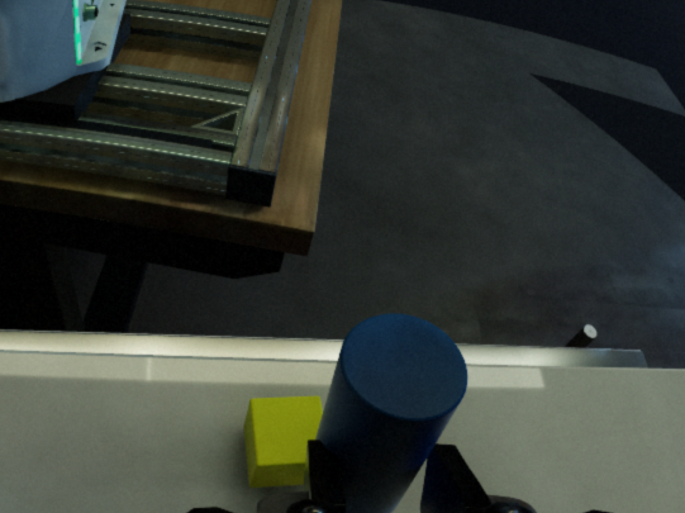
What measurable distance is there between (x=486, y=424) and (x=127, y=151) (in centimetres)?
35.0

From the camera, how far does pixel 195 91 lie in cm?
53.3

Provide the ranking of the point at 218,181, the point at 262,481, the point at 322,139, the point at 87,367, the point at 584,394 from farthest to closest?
1. the point at 322,139
2. the point at 218,181
3. the point at 584,394
4. the point at 87,367
5. the point at 262,481

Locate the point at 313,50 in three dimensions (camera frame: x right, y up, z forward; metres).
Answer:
(-0.029, 0.232, 0.678)

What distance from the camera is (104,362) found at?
0.257m

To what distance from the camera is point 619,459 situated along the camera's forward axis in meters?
0.288

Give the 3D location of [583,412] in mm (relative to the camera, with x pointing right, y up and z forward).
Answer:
(125, -76, 300)

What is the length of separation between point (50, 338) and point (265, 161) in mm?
238

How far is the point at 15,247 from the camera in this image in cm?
57.0

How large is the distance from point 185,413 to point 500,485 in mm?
144

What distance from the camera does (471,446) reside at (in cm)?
27.3

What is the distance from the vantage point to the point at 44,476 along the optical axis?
0.717 ft

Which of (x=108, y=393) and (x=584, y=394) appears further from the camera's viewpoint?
(x=584, y=394)

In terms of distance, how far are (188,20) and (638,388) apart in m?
0.534

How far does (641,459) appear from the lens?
0.291 metres

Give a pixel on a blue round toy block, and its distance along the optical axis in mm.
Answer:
(375, 422), 131 mm

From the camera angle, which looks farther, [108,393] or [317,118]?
[317,118]

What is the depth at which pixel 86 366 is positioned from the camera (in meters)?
0.253
